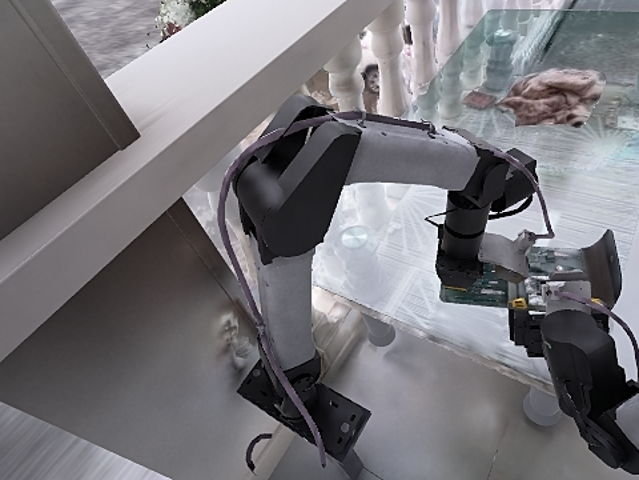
### Find the distance between point (301, 219) and the camera. Report lengths in mm.
359

### Is the distance from the camera to point (614, 376) smaller than the distance from the camera to point (522, 86)? Reply YES or NO.
YES

### i need the depth for point (541, 342)
Report lengths in mm.
561

### Check whether point (557, 71) lies at a greater depth than point (280, 339). Reply YES or NO.
YES

### I want to know how far point (501, 242) is from the camera. Report lengths in mm.
592

